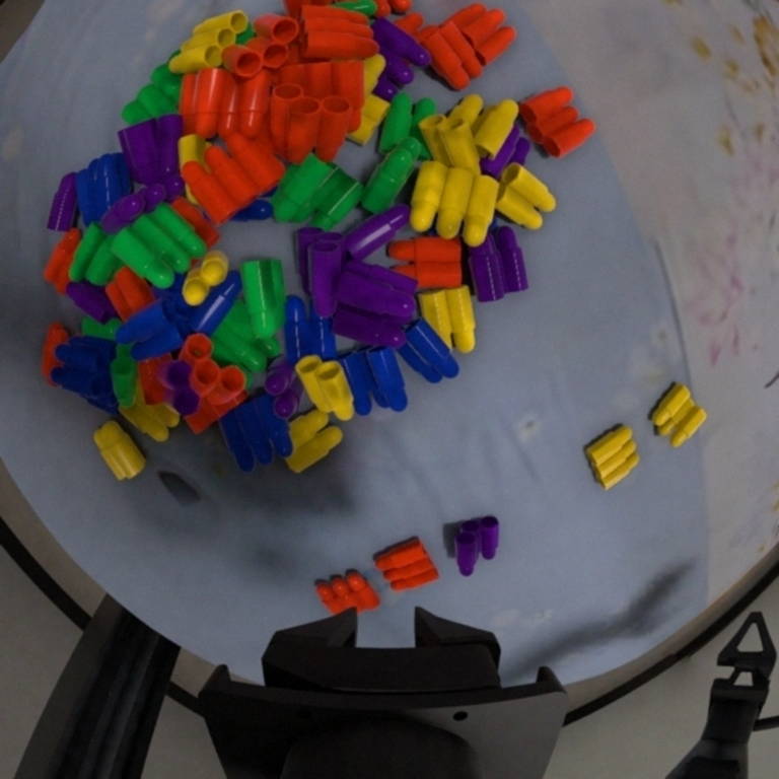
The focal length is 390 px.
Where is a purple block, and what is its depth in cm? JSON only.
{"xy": [124, 206], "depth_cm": 14.0}
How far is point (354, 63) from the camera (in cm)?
13.1
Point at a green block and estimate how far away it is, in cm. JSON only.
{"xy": [303, 181], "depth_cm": 16.7}
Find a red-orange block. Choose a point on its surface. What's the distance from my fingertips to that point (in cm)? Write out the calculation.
Where the fingertips would meet: at (385, 617), depth ≈ 17.4 cm
Red-orange block: at (446, 271), depth ≈ 20.0 cm
Ahead = object depth − fingertip depth = 20.0 − 17.4 = 2.6 cm
Right of the fingertips ≈ 3.3 cm
Down from the fingertips ≈ -18.0 cm
Straight-line distance = √(ahead² + right² + down²) = √(2.6² + 3.3² + (-18.0)²) = 18.5 cm
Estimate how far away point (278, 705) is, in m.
0.073
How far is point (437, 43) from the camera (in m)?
0.148
